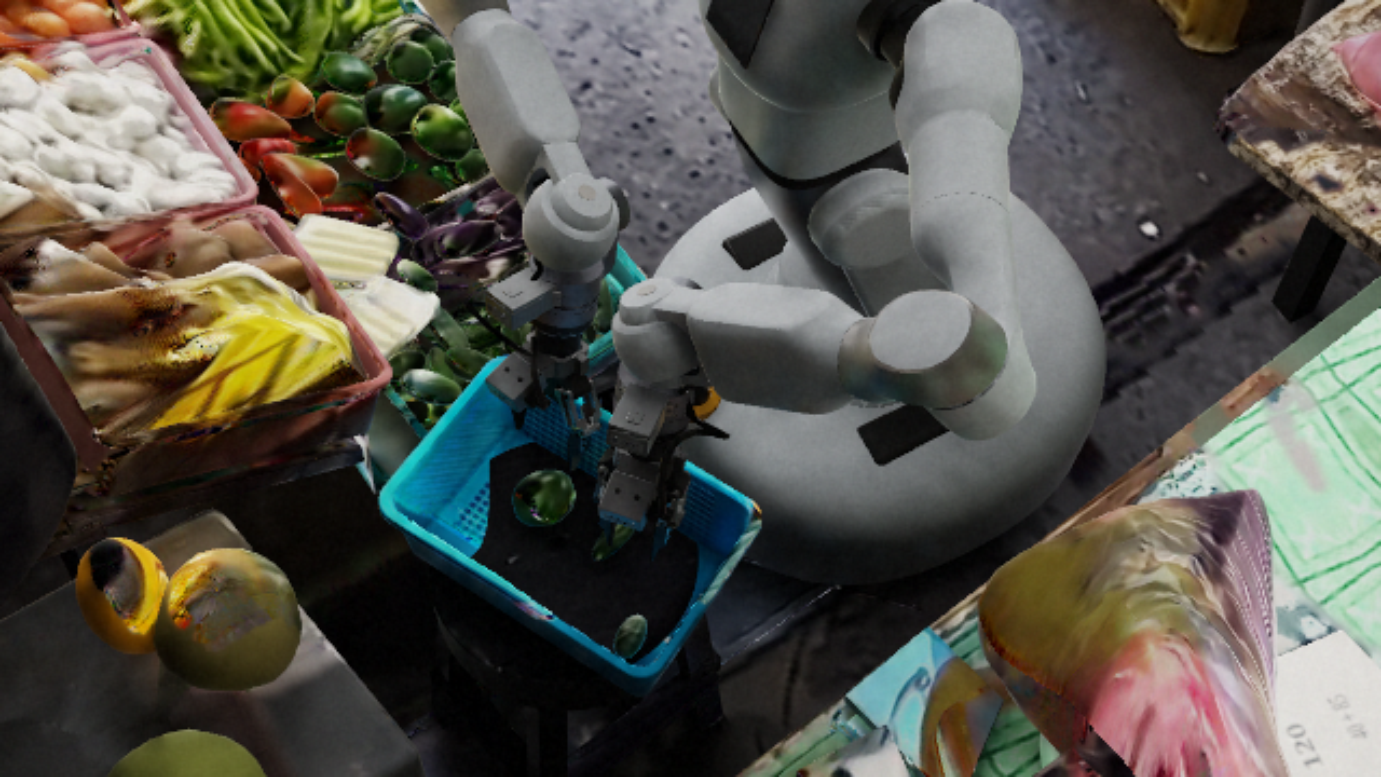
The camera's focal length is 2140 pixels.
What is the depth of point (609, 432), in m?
2.00
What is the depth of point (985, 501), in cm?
270.6
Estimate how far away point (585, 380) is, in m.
2.23
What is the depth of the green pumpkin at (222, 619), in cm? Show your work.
Actual span ≈ 13.1 cm
Endpoints: (158, 619), (301, 619)
Apparent span = 301 − 158 = 143 px
Distance from the camera = focal length × actual span ÷ apparent span = 2140 × 13.1 ÷ 143 = 196.0 cm
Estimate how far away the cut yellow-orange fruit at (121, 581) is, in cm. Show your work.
Actual span ≈ 10.1 cm
Endpoints: (109, 645), (129, 539)
Apparent span = √((129 − 109)² + (645 − 539)²) = 108 px
Distance from the camera = focal length × actual span ÷ apparent span = 2140 × 10.1 ÷ 108 = 200.1 cm
